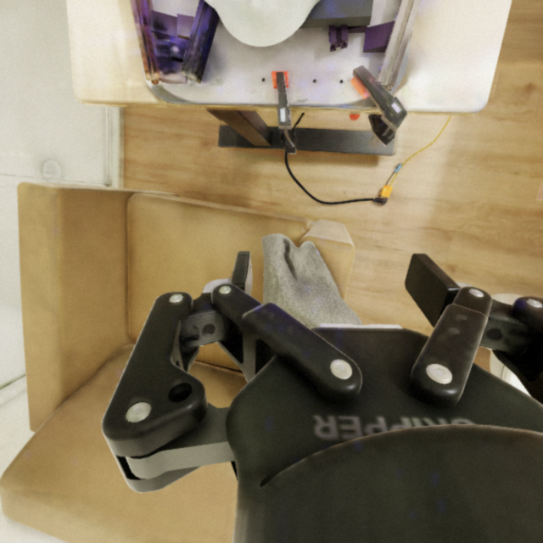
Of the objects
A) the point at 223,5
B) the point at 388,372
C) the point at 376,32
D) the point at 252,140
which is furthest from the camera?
the point at 252,140

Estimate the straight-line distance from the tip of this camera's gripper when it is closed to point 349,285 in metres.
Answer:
1.128

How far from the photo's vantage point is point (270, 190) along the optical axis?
1236 millimetres

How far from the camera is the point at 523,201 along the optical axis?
1053 millimetres

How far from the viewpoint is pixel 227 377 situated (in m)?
0.913

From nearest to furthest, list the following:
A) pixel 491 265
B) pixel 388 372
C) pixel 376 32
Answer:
pixel 388 372, pixel 376 32, pixel 491 265

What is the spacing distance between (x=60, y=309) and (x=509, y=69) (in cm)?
157.6

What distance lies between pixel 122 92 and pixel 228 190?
773mm

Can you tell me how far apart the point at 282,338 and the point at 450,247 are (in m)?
1.273

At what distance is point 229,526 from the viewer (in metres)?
0.595

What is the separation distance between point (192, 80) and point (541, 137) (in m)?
1.209

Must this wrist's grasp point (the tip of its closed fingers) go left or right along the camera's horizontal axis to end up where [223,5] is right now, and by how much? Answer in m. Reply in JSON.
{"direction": "left", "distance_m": 0.094}

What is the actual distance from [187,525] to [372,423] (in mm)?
744

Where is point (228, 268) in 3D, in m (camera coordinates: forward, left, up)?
(0.830, 0.124, 0.009)

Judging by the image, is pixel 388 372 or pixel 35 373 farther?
pixel 35 373

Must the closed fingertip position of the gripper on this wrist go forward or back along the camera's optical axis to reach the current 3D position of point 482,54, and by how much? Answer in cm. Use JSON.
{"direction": "forward", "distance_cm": 23.1}

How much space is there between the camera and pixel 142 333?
0.092 meters

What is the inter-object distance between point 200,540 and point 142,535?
0.394 feet

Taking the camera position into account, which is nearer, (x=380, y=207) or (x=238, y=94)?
(x=238, y=94)

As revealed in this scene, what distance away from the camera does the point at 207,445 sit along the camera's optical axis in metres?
0.070

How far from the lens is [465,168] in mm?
1068

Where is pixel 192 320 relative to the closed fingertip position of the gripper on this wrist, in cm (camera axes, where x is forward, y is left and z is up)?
(-6.2, 6.3, -2.7)

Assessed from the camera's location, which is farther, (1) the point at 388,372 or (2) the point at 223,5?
(2) the point at 223,5

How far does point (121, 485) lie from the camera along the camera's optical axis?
0.634 metres

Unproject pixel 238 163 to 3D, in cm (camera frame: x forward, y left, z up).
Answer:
(123.8, 14.1, 46.8)

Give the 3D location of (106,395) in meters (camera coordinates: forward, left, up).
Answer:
(0.811, 0.468, -0.352)

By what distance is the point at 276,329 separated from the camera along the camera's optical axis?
0.088 metres
